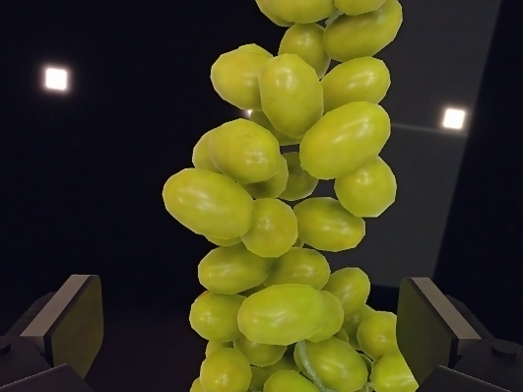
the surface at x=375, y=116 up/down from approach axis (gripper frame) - Up 2.1 inches
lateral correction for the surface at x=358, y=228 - Right
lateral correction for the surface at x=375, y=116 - Right
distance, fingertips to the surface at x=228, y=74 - 3.1 inches
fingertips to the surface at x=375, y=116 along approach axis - 0.5 inches
